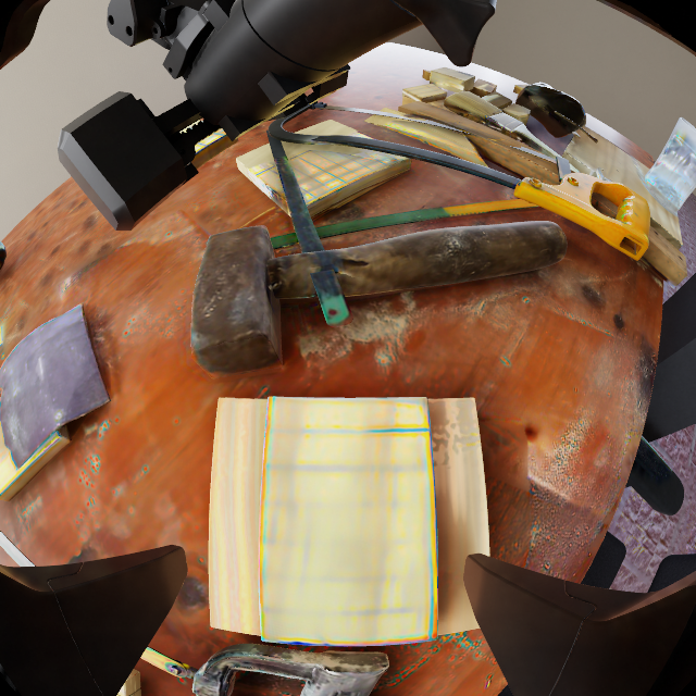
Please give distance of the purple sandpaper located at x=48, y=361 from the point at x=513, y=240.
They're about 342 millimeters apart.
For this image, determine the depth of the yellow handled hacksaw located at x=579, y=206.
Estimated at 201 millimeters.
Can you tell me whether the purple sandpaper located at x=48, y=361 or the wood block located at x=465, y=84 is closer to the camera?
That would be the purple sandpaper.
How much distance lies between the point at x=649, y=422 and the yellow handled hacksaw located at x=579, y=206, point to point?
About 423 millimeters apart.
Judging from the image, how far is the wood block located at x=465, y=84 from the brown hammer located at x=224, y=293?
roughly 476 millimeters
Let me know the depth of the brown hammer located at x=224, y=293.
That's 164 millimeters.
